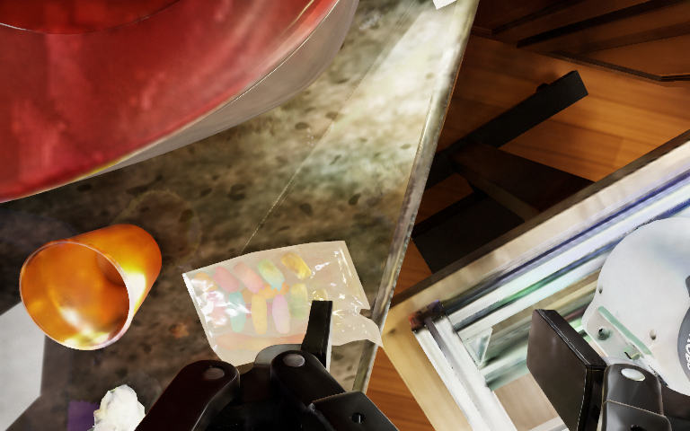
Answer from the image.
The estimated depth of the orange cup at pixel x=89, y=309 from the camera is 14.7 inches.
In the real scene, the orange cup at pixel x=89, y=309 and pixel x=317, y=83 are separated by 9.9 inches, point to point.
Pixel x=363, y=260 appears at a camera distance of 16.2 inches.
